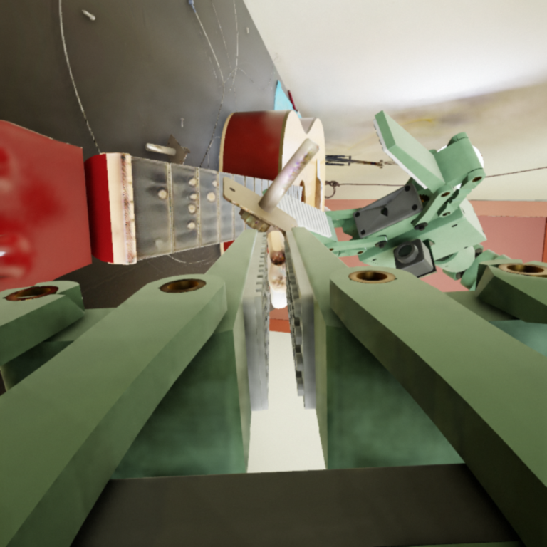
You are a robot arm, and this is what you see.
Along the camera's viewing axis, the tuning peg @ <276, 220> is 13.1 cm out.
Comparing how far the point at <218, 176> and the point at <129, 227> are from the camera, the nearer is the point at <129, 227>.
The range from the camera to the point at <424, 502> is 2.1 cm.
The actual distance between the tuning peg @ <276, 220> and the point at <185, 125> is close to 31.4 cm.
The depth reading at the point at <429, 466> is 2.3 cm.
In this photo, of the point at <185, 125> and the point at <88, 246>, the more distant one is the point at <185, 125>.
